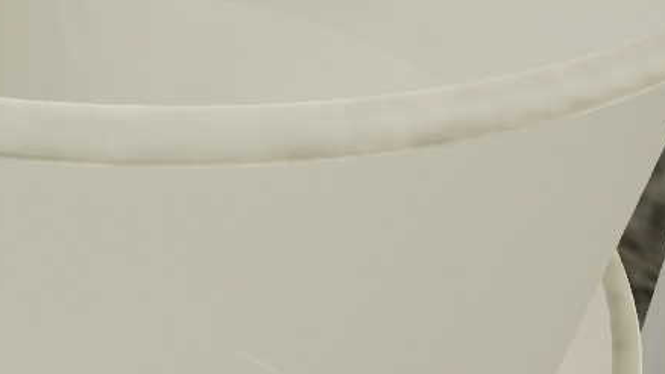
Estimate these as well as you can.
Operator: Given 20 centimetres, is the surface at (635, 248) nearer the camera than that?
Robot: No
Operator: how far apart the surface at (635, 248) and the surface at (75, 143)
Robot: Approx. 22.4 centimetres
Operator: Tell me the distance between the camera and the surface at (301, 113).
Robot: Approx. 4.0 centimetres
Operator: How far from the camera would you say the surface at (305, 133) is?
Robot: Approx. 4.0 centimetres
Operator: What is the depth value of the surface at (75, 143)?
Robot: Approx. 3.8 centimetres
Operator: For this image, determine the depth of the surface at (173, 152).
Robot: Approx. 3.9 centimetres
